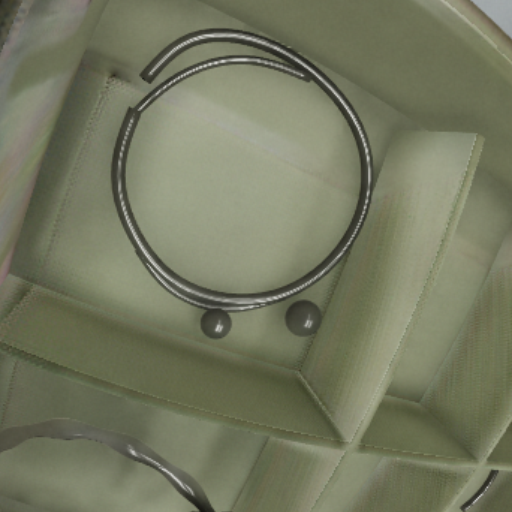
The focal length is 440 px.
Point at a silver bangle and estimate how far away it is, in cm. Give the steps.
Position in the image: (198, 297)
Endpoints: (142, 70), (328, 272)
Span in pixels = √((328 − 142)² + (272 − 70)²) = 275 px
Real span ≈ 7.1 cm
Depth = focal length × real span / span in pixels = 440 × 7.1 / 275 = 11.4 cm
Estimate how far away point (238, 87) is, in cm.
10.5
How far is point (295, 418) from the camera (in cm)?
9.4
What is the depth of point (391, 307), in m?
0.10
